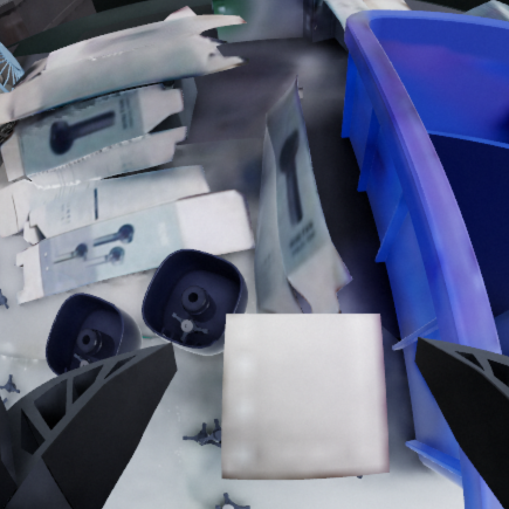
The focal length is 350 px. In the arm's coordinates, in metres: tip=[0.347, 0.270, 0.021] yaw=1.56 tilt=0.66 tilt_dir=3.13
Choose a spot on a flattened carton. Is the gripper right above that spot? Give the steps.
Flattened carton: at (316, 268)
Going straight down, the gripper lands at: (295, 375)
Error right in the image ≈ 0.017 m
Error up in the image ≈ 0.085 m
Image right, in the arm's axes = (cos(yaw), sin(yaw)) = (cos(1.56), sin(1.56)) = (0.011, 1.000)
Image up, in the arm's axes = (-sin(yaw), cos(yaw)) = (-1.000, 0.011)
Move = error right × image right + error up × image up = 0.017 × (0.011, 1.000) + 0.085 × (-1.000, 0.011) = (-0.085, 0.018) m
Target = tip + move = (0.347, 0.270) + (-0.085, 0.018) = (0.262, 0.288) m
Length of the move = √((-0.085)² + 0.018²) = 0.087 m
Lined up (within 0.02 m)? 0.087 ≥ 0.02, so no
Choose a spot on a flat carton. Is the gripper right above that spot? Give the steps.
Flat carton: at (76, 267)
Going straight down, the gripper lands at: (295, 375)
Error right in the image ≈ -0.247 m
Error up in the image ≈ 0.131 m
Image right, in the arm's axes = (cos(yaw), sin(yaw)) = (cos(1.56), sin(1.56)) = (0.011, 1.000)
Image up, in the arm's axes = (-sin(yaw), cos(yaw)) = (-1.000, 0.011)
Move = error right × image right + error up × image up = -0.247 × (0.011, 1.000) + 0.131 × (-1.000, 0.011) = (-0.134, -0.246) m
Target = tip + move = (0.347, 0.270) + (-0.134, -0.246) = (0.213, 0.024) m
Length of the move = √((-0.134)² + (-0.246)²) = 0.280 m
Lined up (within 0.02 m)? 0.280 ≥ 0.02, so no
